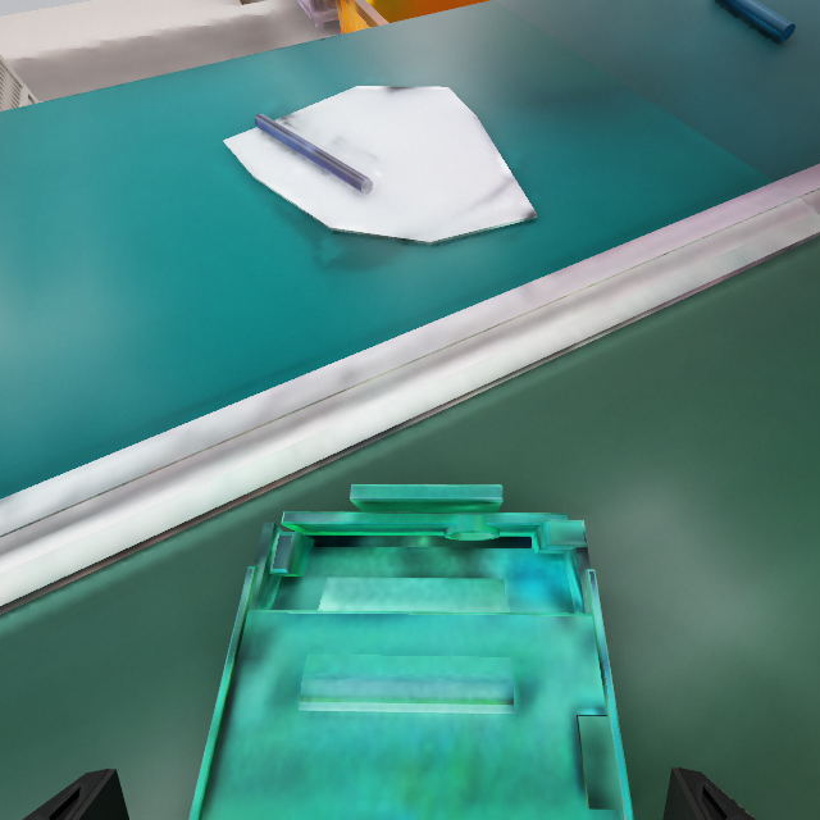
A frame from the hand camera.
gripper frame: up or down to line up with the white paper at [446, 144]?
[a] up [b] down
[a]
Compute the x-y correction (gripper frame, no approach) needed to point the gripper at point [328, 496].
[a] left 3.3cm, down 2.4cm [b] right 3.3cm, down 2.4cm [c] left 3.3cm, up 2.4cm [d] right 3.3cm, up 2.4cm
[c]
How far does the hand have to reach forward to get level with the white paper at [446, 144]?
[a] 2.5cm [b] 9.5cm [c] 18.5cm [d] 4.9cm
[c]
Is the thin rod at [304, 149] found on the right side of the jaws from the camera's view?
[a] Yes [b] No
[b]
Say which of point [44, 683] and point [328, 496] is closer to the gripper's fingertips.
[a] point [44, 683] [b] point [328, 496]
[b]
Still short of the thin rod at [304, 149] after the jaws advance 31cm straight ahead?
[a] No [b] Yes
[a]
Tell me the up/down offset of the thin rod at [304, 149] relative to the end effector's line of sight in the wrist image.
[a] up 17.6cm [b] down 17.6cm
[a]
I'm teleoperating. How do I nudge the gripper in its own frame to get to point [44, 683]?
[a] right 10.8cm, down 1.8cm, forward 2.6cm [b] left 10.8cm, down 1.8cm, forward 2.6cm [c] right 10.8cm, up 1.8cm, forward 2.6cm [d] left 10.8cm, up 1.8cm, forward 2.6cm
[b]
